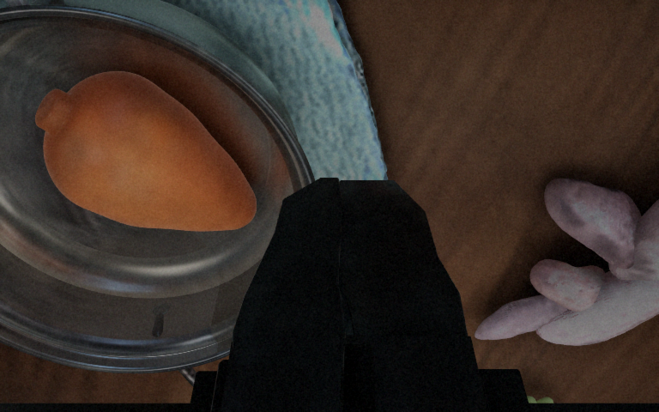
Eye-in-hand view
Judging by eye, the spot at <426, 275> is 10 cm from the camera.
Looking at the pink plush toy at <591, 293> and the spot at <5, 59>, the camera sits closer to the spot at <5, 59>.
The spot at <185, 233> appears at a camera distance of 21 cm.
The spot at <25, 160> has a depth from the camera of 19 cm.
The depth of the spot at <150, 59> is 18 cm.
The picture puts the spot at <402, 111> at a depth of 19 cm.
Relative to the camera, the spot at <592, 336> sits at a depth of 22 cm.
